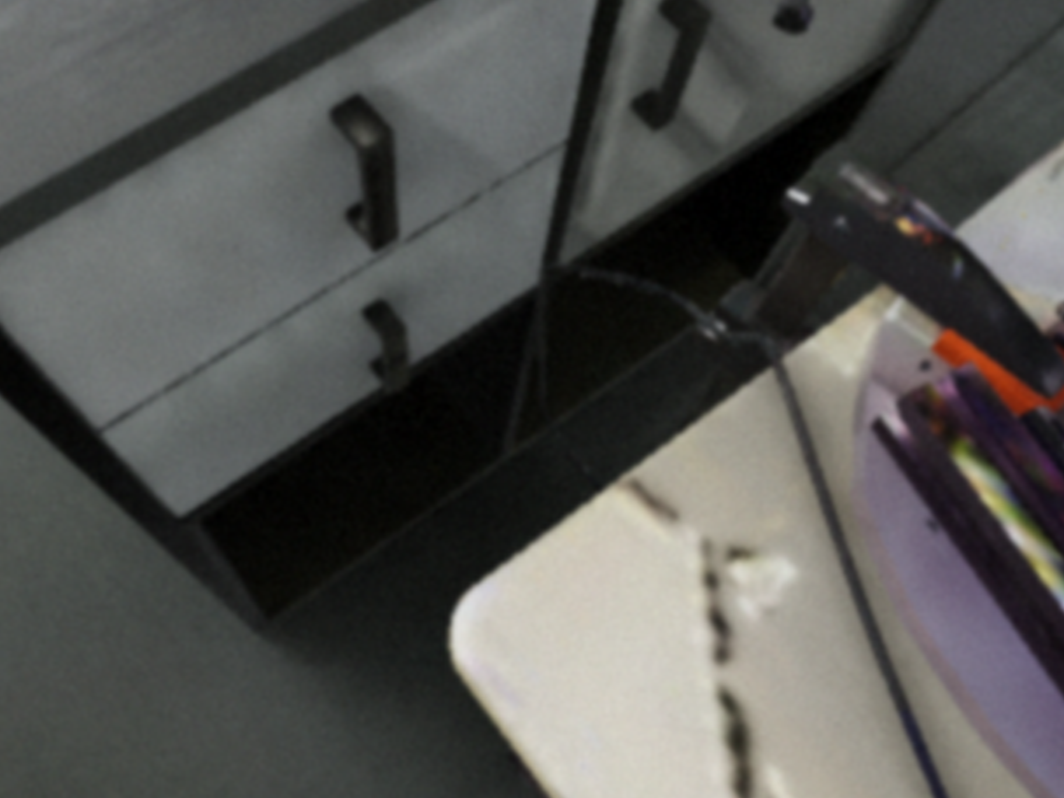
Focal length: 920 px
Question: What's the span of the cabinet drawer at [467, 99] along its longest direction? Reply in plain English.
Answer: At full length, the cabinet drawer at [467, 99] measures close to 31.9 centimetres.

